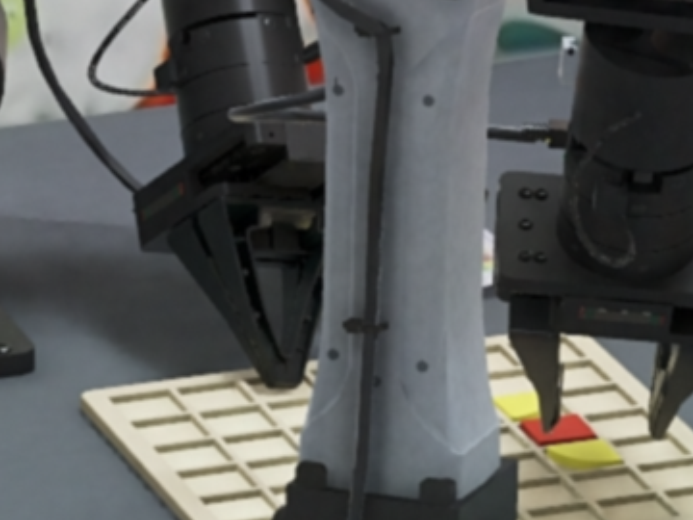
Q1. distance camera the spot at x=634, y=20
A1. The distance between the lens and the spot at x=634, y=20 is 2.91 m.

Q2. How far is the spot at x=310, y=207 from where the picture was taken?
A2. The distance from the camera to the spot at x=310, y=207 is 3.21 m.

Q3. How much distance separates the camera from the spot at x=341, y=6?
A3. The camera sees the spot at x=341, y=6 at a depth of 2.64 m.

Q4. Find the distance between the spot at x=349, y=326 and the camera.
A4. From the lens, the spot at x=349, y=326 is about 2.68 m away.

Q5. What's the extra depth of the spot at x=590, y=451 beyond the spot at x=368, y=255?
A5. Relative to the camera, the spot at x=590, y=451 is deeper than the spot at x=368, y=255 by 0.45 m.

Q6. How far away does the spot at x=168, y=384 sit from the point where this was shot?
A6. The range from the camera to the spot at x=168, y=384 is 3.20 m.

